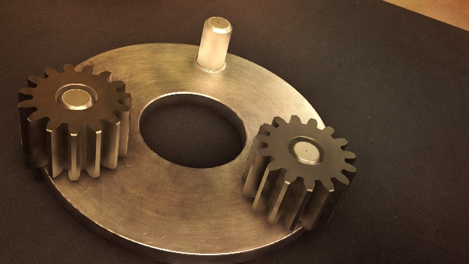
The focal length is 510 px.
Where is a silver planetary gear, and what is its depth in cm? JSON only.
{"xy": [293, 191], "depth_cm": 19.5}
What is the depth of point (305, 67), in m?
0.309
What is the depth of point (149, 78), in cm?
25.6
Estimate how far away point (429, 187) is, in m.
0.253
